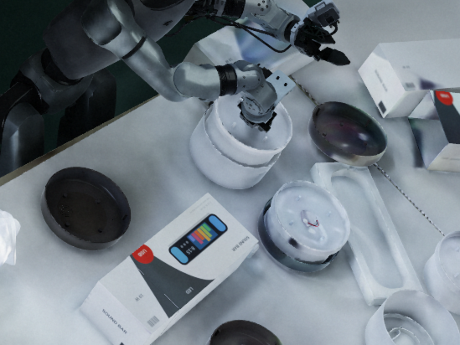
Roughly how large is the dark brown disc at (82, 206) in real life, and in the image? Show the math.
Real size ≈ 18.1 cm
Endpoints: (52, 175), (117, 241)
Size in pixels = sqrt((117 - 52)^2 + (241 - 175)^2) = 93 px
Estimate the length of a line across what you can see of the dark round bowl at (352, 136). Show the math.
Real size ≈ 18.0 cm
Endpoints: (310, 115), (383, 152)
Size in pixels = sqrt((383 - 310)^2 + (152 - 115)^2) = 82 px
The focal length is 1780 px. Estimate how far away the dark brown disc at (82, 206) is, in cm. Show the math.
Distance from the camera = focal length * real size / size in pixels = 1780 * 18.1 / 93 = 346.4 cm
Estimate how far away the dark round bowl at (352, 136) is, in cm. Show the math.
Distance from the camera = focal length * real size / size in pixels = 1780 * 18.0 / 82 = 390.7 cm
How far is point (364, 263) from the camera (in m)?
3.58
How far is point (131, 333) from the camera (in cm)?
318.2
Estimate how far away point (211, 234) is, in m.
3.35
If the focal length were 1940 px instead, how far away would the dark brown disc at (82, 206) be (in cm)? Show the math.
Distance from the camera = focal length * real size / size in pixels = 1940 * 18.1 / 93 = 377.6 cm
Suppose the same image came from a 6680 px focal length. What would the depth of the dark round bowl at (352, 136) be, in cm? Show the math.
Distance from the camera = focal length * real size / size in pixels = 6680 * 18.0 / 82 = 1466.3 cm
